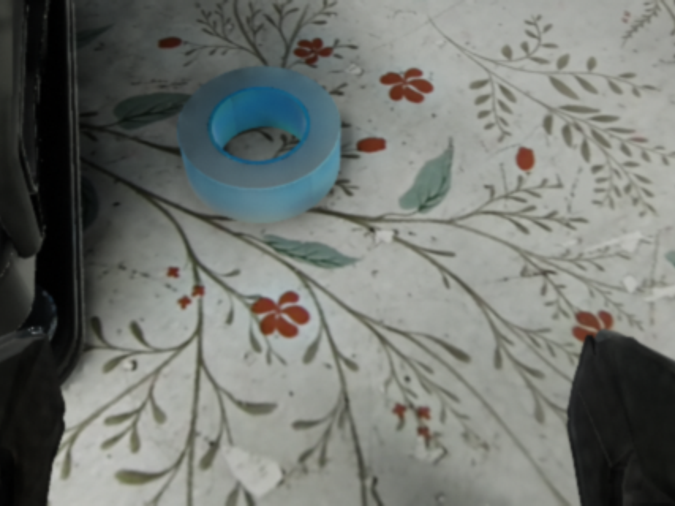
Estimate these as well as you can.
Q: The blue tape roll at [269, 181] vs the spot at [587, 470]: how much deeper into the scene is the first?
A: 13.4 cm
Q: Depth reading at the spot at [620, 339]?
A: 7.7 cm
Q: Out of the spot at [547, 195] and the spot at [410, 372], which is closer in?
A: The spot at [410, 372]
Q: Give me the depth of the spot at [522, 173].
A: 24.6 cm
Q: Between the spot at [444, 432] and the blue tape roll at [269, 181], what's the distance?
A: 8.4 cm
